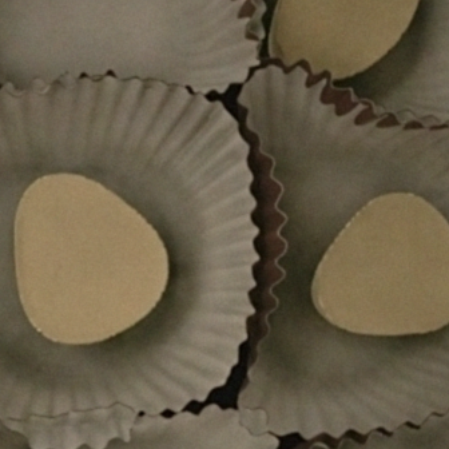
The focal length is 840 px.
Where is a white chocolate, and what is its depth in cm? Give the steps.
Position in the image: (426, 271)
Endpoints: (342, 328), (448, 223)
Size in the image = √((448 − 342)² + (328 − 223)²) = 149 px
Actual size ≈ 3.4 cm
Depth = focal length × actual size / size in the image = 840 × 3.4 / 149 = 19.2 cm
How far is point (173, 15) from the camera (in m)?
0.194
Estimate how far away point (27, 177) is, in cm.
18.9
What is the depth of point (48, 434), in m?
0.163
